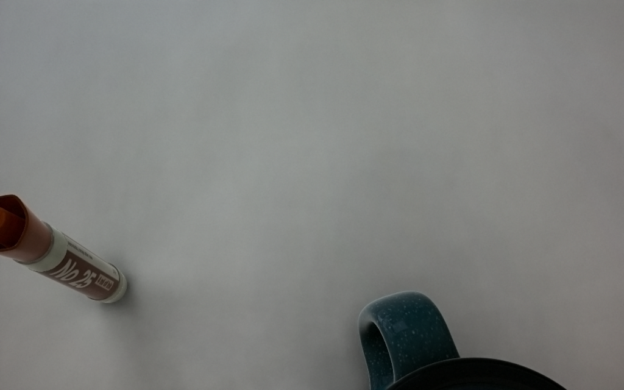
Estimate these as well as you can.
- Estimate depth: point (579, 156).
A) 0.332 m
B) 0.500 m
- A) 0.332 m
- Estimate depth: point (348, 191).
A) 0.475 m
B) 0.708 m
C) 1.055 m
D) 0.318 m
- D) 0.318 m
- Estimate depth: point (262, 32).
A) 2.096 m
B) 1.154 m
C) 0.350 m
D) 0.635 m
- C) 0.350 m
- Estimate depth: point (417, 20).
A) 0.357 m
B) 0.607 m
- A) 0.357 m
